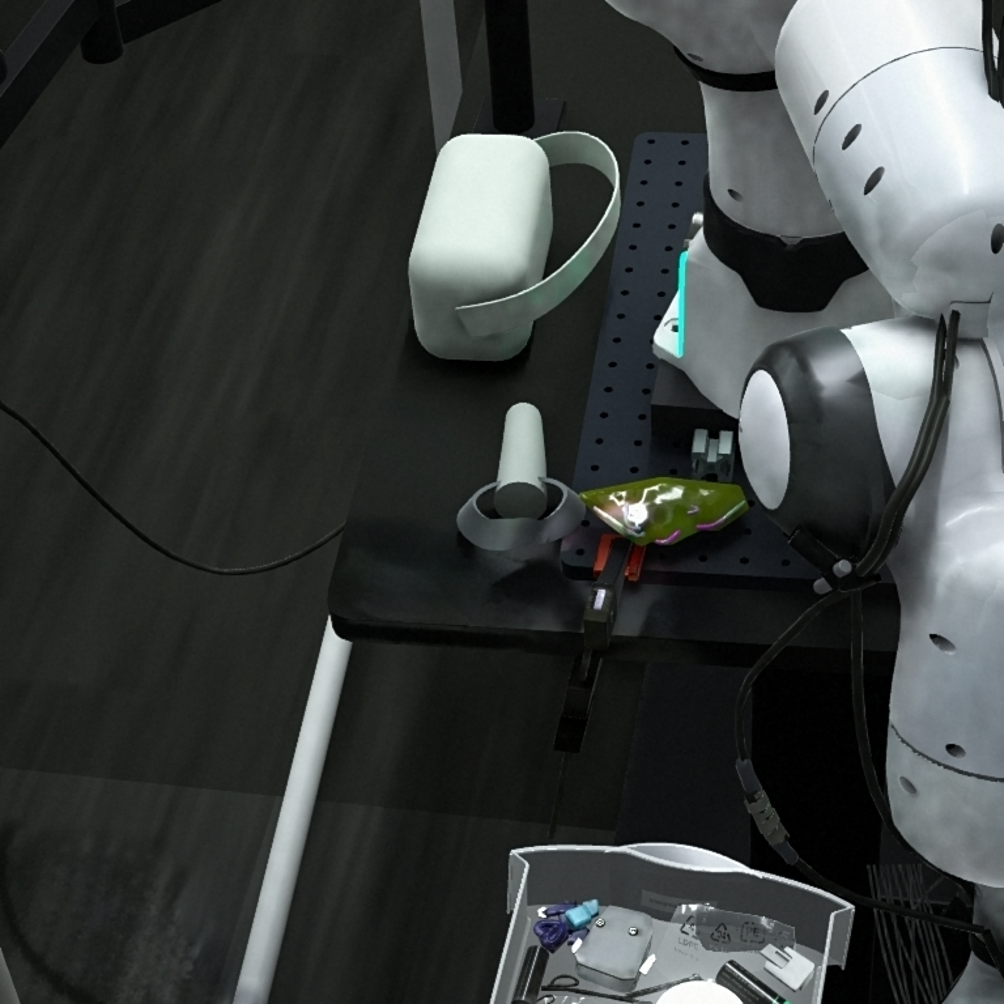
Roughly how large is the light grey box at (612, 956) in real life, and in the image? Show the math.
Actual span ≈ 4.2 cm
Opposite edges: (602, 985), (630, 909)
Apparent span = √((630 - 602)² + (985 - 909)²) = 81 px
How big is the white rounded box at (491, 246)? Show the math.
Actual span ≈ 12.9 cm
Opposite edges: (413, 246), (607, 246)
Apparent span = 607 - 413 = 194 px
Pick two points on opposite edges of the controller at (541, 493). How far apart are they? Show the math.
Actual span ≈ 6.2 cm
Opposite edges: (498, 472), (585, 514)
Apparent span = √((585 - 498)² + (514 - 472)²) = 97 px
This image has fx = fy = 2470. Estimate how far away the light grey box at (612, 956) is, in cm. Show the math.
Depth = focal length × actual span / apparent span = 2470 × 4.2 / 81 = 128.1 cm
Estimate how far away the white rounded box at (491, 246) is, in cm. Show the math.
Depth = focal length × actual span / apparent span = 2470 × 12.9 / 194 = 164.2 cm
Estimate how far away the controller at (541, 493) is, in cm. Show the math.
Depth = focal length × actual span / apparent span = 2470 × 6.2 / 97 = 157.9 cm
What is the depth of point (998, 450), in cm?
117.4
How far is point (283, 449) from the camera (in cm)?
290.6
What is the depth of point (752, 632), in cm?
149.3
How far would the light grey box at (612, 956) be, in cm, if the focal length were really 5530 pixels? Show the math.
Depth = focal length × actual span / apparent span = 5530 × 4.2 / 81 = 286.7 cm
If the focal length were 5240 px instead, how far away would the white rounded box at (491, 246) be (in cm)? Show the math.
Depth = focal length × actual span / apparent span = 5240 × 12.9 / 194 = 348.4 cm
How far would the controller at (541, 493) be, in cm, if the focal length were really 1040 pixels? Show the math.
Depth = focal length × actual span / apparent span = 1040 × 6.2 / 97 = 66.5 cm
